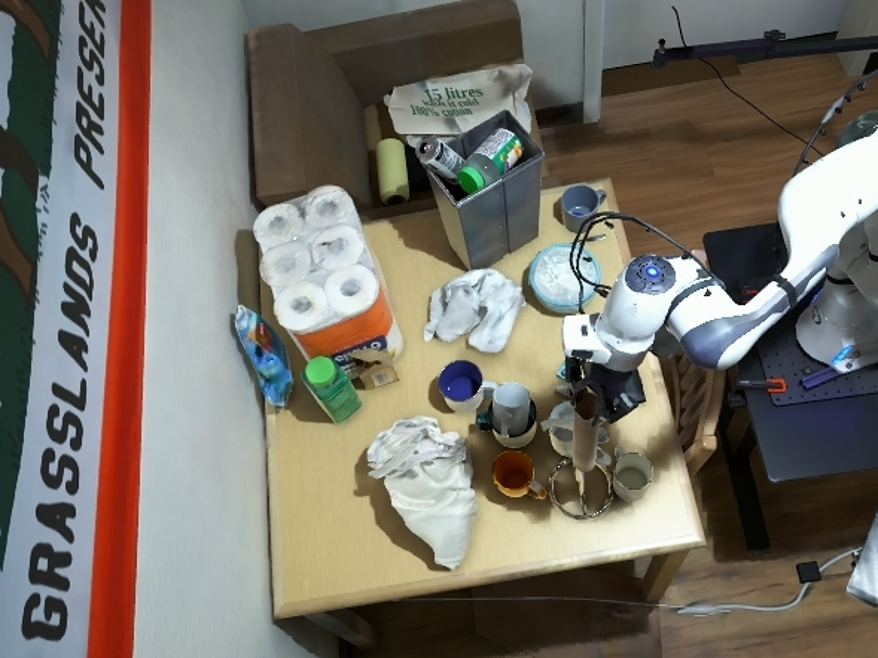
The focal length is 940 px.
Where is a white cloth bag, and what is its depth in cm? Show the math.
Position in the image: (426, 460)
Edges: (393, 424), (471, 529)
Apparent size = √((471 − 393)² + (529 − 424)²) = 131 px
Physical size ≈ 26.8 cm
Distance = focal length × physical size / apparent size = 940 × 26.8 / 131 = 192.3 cm
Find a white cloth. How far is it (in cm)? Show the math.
Position in the image: (481, 305)
Edges: (431, 300), (517, 315)
Apparent size = √((517 − 431)² + (315 − 300)²) = 87 px
Physical size ≈ 20.1 cm
Distance = focal length × physical size / apparent size = 940 × 20.1 / 87 = 217.2 cm
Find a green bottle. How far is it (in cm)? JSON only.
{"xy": [334, 399], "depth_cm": 197.7}
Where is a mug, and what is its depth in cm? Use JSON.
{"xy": [526, 436], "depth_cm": 196.7}
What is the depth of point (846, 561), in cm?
256.1
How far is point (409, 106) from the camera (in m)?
2.73
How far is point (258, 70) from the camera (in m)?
2.50
